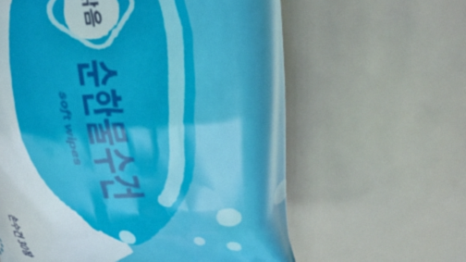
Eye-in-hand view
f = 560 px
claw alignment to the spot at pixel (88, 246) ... left by 5.3 centimeters / down by 6.3 centimeters
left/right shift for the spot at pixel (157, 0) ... left by 2.9 centimeters
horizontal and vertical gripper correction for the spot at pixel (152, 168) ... left by 3.3 centimeters / down by 3.9 centimeters
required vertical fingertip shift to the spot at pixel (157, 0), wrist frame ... up by 0.2 centimeters
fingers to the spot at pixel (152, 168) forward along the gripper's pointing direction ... 3.8 centimeters
